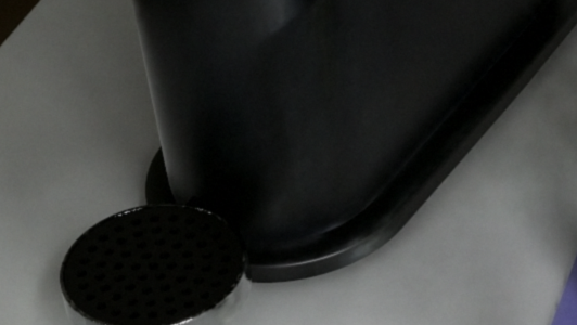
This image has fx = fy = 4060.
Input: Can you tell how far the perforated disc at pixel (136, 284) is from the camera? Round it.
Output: 192 cm
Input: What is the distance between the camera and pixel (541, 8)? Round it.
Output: 206 cm
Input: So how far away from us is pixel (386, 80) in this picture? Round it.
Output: 195 cm
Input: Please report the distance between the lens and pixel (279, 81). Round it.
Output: 189 cm
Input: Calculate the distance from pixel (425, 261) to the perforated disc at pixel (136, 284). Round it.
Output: 14 cm
